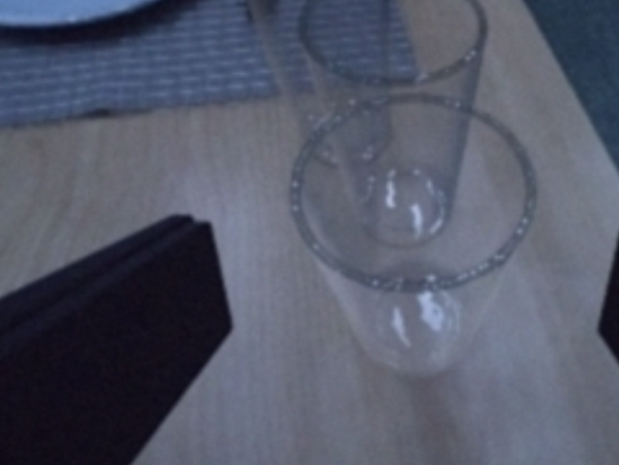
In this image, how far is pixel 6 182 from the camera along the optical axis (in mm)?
304

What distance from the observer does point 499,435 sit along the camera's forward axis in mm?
152

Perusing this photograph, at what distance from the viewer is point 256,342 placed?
207 millimetres

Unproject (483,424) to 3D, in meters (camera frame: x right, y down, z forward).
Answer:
(0.080, 0.086, 0.156)

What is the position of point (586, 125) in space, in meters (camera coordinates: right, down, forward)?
(0.188, -0.071, 0.227)

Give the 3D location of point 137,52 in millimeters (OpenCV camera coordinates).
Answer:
(-103, -124, 350)

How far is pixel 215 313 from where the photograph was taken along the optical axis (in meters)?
0.08

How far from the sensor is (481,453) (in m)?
0.15

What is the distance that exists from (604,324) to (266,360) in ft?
0.53

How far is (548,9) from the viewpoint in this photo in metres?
1.22

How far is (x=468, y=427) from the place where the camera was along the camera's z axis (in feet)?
0.52

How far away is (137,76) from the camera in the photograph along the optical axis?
1.094ft

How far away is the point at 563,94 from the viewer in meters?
0.24

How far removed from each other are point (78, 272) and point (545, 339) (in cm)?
18.4
